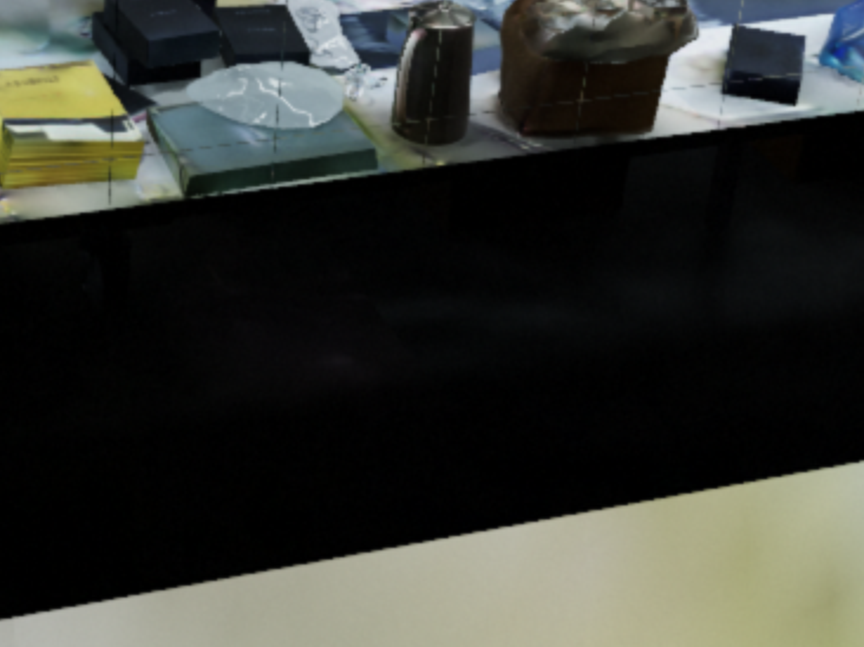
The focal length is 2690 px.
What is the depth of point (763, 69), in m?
4.292
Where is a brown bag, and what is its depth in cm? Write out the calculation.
Pixel: (544, 31)
Edges: (500, 51), (691, 41)
Span in pixels = √((691 − 500)² + (51 − 41)²) = 191 px
Real span ≈ 29.1 cm
Distance = focal length × real span / span in pixels = 2690 × 29.1 / 191 = 409.8 cm
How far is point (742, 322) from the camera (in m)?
5.115
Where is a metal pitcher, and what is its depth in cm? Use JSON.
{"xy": [428, 20], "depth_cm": 400.9}
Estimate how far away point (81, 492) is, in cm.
450.5
